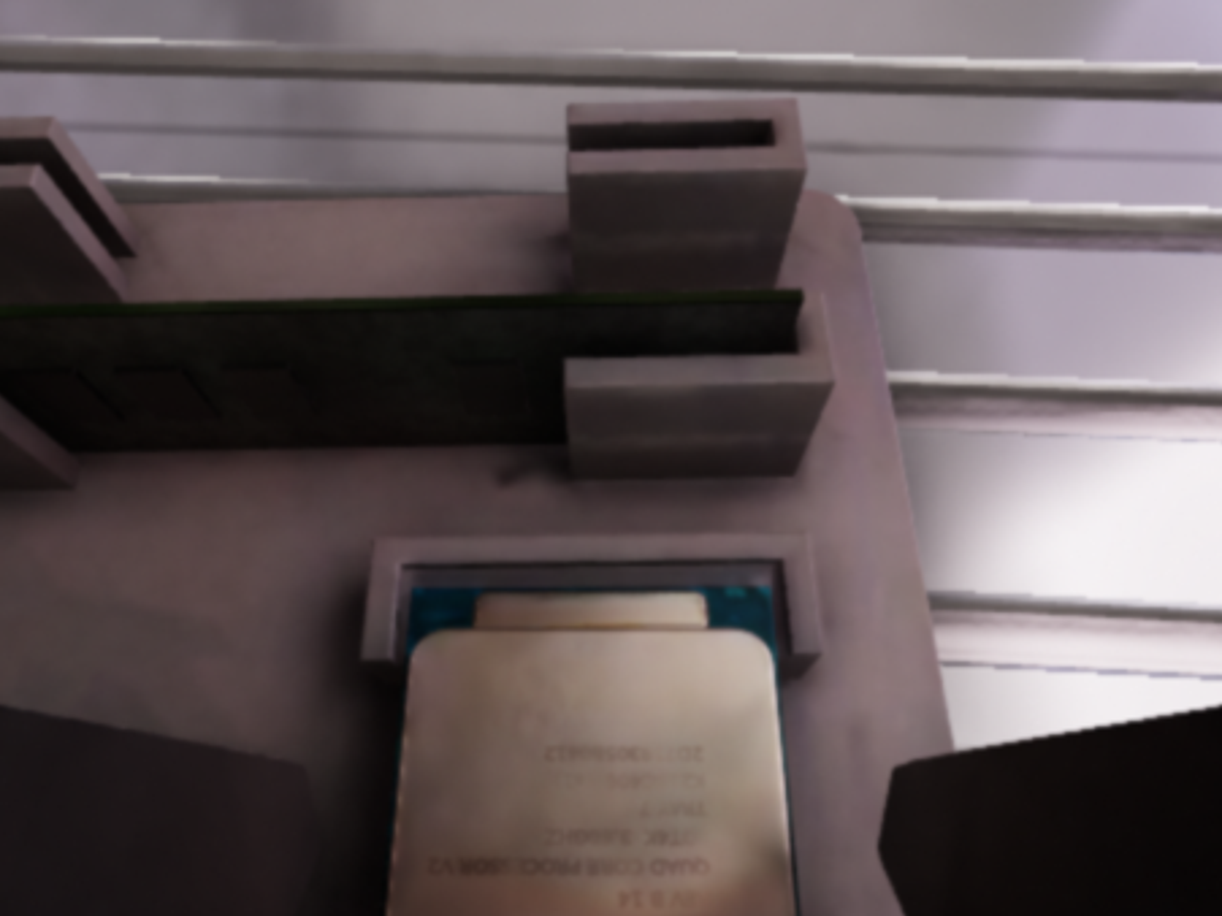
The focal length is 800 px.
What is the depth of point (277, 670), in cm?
11.0
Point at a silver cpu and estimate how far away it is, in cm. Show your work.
Position in the image: (643, 776)
Endpoints: (388, 827), (793, 827)
Apparent size = 793 − 388 = 405 px
True size ≈ 4.4 cm
Distance from the camera = focal length × true size ÷ apparent size = 800 × 4.4 ÷ 405 = 8.7 cm
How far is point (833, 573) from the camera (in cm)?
11.4
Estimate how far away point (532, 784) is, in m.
0.088
